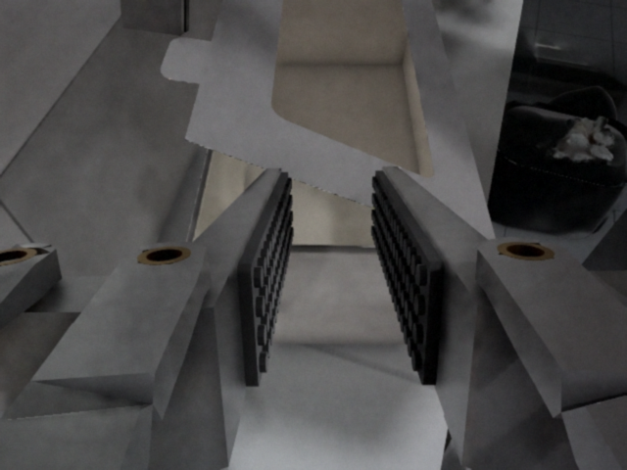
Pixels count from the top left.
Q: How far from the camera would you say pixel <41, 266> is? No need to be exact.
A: 2 in
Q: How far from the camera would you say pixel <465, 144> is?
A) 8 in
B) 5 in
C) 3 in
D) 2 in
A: A) 8 in
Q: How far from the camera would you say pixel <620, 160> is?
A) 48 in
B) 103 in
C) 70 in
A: A) 48 in
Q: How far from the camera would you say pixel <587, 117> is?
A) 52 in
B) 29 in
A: A) 52 in
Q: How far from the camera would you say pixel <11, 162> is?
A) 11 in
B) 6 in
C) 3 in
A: B) 6 in
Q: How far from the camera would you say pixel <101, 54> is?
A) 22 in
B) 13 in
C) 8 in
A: C) 8 in
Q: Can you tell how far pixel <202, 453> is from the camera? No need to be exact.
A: 2 in
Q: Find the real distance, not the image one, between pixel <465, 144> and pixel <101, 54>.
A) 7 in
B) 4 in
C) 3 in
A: A) 7 in
